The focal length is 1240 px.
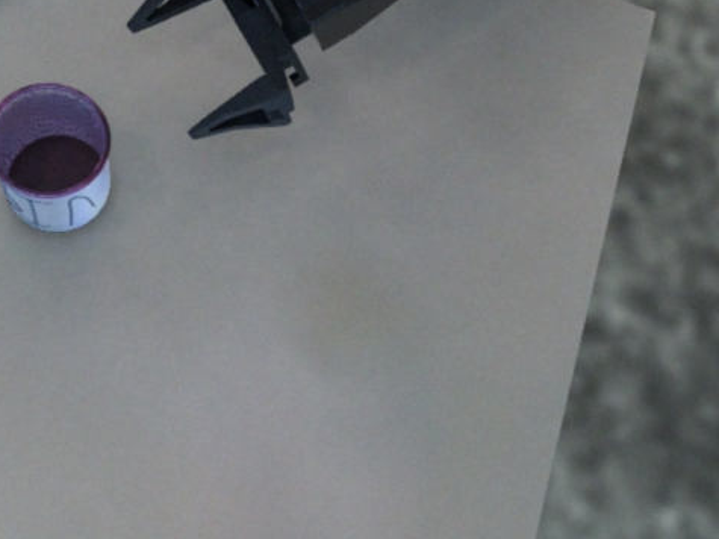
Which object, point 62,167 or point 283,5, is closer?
point 283,5

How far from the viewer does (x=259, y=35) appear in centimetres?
92.4

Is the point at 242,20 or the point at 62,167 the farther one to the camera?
the point at 62,167

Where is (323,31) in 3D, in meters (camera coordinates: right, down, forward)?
(-0.028, -0.181, 0.943)

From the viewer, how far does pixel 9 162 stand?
3.238 ft

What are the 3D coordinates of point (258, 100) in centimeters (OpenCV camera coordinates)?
(-7.5, -12.5, 91.7)

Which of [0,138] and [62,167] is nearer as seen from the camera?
[0,138]

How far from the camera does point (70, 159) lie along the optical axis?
1.003m

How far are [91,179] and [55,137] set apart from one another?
123 mm

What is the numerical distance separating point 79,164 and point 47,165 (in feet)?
0.082

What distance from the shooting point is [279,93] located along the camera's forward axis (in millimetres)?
914

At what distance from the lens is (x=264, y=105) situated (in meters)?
0.922

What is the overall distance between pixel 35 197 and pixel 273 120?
0.623 ft

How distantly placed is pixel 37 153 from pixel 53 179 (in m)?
0.026

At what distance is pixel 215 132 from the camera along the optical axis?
95.7 cm

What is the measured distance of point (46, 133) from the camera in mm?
1002

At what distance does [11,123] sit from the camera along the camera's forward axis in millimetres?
943
